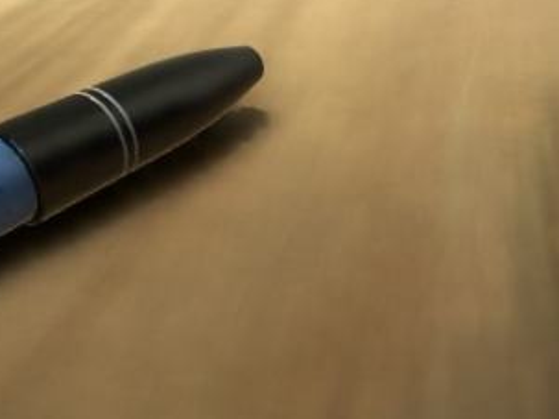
Need depth of the spot at column 141, row 102 from the camera. No need to be exact.
11 centimeters
The spot at column 523, row 87 — depth? No need to be exact.
15 centimeters
From where this photo was taken, how far away is the spot at column 69, row 98? No need to be exact.
11 centimeters
Depth comparison between the spot at column 303, row 102 and the spot at column 257, row 329: which is farther?
the spot at column 303, row 102
camera to the spot at column 15, row 371 distance pls
No need to be exact.
8 centimeters
Based on this photo, what's the distance between the spot at column 334, row 388 and the spot at column 303, row 102? No need to be exact.
7 centimeters
Checking: how far is the spot at column 334, row 388 from my camera right now? No need to be exact.
8 centimeters
Based on this photo, what's the distance between the spot at column 141, row 102 and the spot at column 15, row 371? No need to be exact.
4 centimeters
